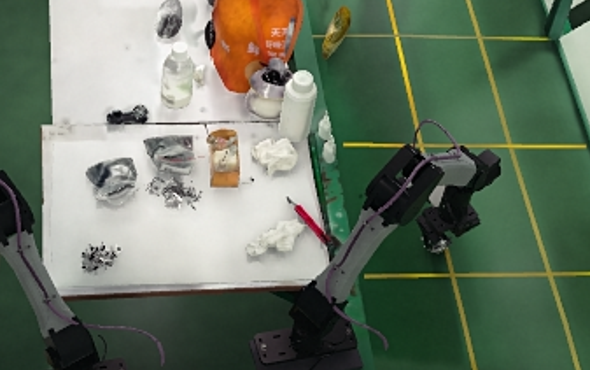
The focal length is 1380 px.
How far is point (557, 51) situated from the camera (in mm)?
3396

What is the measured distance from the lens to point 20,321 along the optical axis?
11.735ft

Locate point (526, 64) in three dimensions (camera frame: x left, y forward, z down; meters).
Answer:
(-0.555, 3.359, -0.290)

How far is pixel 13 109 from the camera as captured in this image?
4.01m

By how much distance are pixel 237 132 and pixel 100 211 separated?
0.38 m

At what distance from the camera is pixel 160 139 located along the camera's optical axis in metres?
3.03

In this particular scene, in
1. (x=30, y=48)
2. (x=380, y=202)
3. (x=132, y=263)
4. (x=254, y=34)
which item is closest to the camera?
(x=380, y=202)

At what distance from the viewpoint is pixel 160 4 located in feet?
10.88

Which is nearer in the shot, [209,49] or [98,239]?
[98,239]

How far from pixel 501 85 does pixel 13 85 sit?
1.53m

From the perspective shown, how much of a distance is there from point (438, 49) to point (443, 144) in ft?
0.97

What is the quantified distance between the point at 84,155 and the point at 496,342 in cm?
96.8

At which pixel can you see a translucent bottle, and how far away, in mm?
(175,74), 3041 mm

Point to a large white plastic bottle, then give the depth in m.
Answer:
[300,127], 3.050 m

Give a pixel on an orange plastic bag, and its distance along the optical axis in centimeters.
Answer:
(272, 16), 309.0 centimeters

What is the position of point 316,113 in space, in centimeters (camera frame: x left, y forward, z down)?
(-4.8, 317.4, -16.5)

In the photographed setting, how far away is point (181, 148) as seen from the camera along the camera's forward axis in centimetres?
300.1

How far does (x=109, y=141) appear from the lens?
303.7 cm

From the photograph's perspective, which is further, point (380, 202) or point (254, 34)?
point (254, 34)

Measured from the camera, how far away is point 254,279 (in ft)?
9.37

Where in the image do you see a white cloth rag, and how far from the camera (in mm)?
(280,239), 2906 mm
